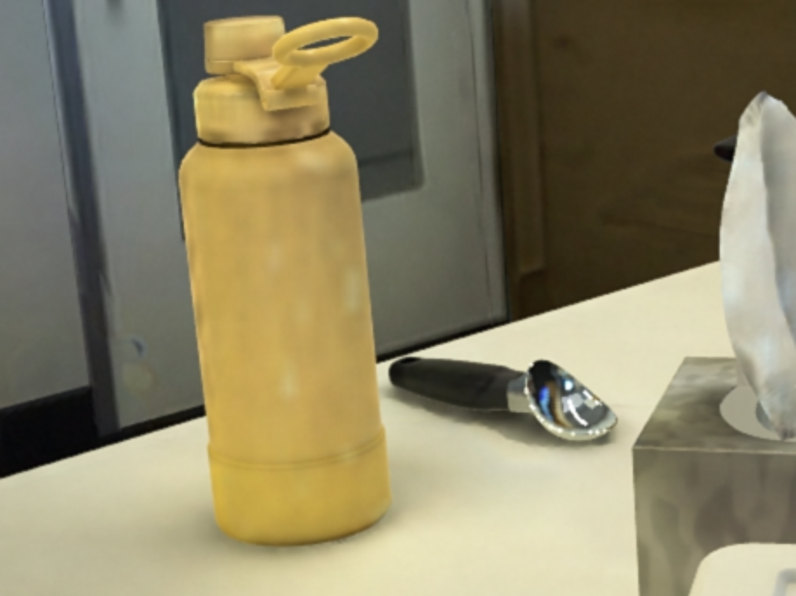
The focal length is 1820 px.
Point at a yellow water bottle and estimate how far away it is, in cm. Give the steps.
Pixel: (262, 399)
Endpoints: (275, 15), (291, 545)
Size in pixels = sqrt((291 - 275)^2 + (545 - 15)^2) = 530 px
Physical size ≈ 26.6 cm
Distance = focal length * physical size / size in pixels = 1820 * 26.6 / 530 = 91.3 cm
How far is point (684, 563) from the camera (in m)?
0.674
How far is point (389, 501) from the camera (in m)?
0.955
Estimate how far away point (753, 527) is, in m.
0.663
